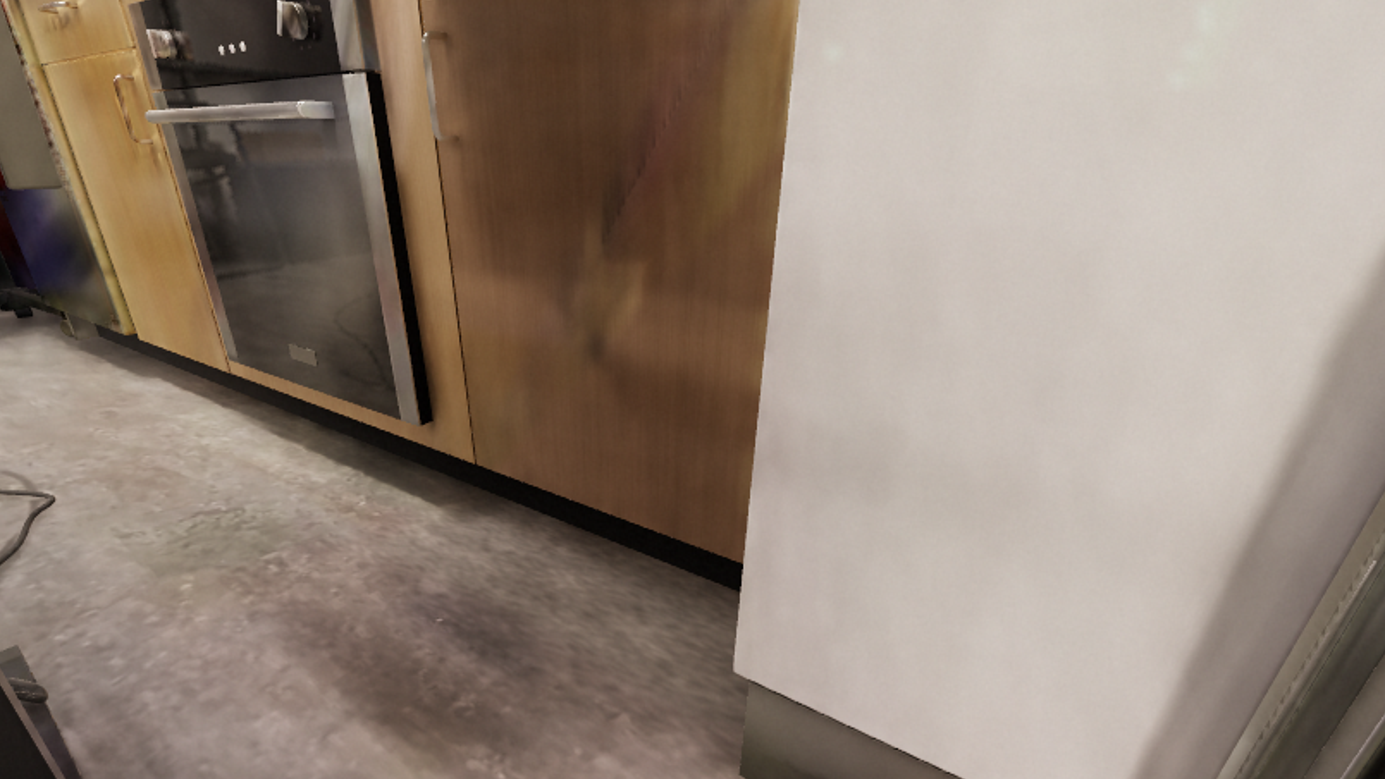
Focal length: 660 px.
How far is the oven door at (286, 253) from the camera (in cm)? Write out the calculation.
Actual span ~ 46.0 cm
Edges: (261, 82), (307, 386)
Span in the image = sqrt((307 - 261)**2 + (386 - 82)**2) = 307 px
Distance = focal length * actual span / span in the image = 660 * 46.0 / 307 = 98.9 cm
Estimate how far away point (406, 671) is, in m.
0.762
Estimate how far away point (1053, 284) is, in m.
0.335
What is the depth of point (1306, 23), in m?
0.257
